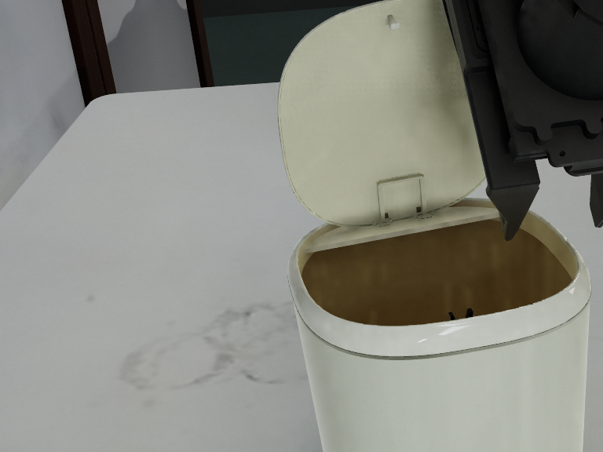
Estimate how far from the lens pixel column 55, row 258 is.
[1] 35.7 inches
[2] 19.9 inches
1
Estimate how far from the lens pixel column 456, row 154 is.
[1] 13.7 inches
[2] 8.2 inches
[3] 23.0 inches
3
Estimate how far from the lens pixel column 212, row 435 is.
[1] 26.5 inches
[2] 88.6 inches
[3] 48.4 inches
1
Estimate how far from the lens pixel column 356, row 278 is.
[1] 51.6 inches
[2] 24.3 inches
2
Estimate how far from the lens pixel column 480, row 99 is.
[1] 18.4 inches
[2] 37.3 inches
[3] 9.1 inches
1
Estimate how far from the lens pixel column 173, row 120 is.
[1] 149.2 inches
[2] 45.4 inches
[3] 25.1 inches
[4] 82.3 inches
2
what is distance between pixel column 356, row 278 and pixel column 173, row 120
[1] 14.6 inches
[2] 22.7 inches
2
